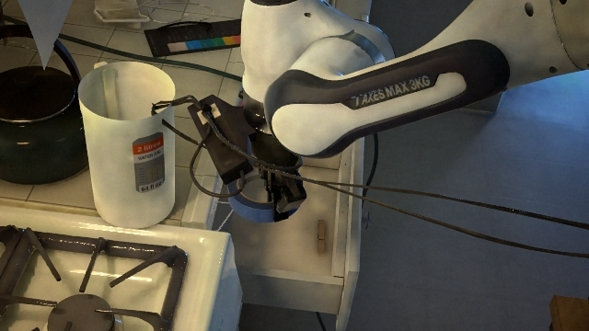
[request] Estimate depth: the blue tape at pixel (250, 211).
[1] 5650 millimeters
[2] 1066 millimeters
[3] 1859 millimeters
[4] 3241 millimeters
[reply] 2
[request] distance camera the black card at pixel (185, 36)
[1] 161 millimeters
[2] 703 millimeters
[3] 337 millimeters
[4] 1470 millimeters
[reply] 4
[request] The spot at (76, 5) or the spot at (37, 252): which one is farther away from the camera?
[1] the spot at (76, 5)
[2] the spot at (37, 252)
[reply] 1
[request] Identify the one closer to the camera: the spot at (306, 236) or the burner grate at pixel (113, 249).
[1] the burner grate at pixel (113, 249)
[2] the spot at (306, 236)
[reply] 1
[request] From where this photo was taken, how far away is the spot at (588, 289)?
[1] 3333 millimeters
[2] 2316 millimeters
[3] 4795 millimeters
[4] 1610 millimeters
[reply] 2
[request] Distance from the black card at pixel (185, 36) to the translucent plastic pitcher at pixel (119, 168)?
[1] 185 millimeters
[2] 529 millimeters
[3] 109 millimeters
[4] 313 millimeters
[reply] 2
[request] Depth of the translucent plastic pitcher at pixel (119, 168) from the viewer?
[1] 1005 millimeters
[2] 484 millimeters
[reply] 1
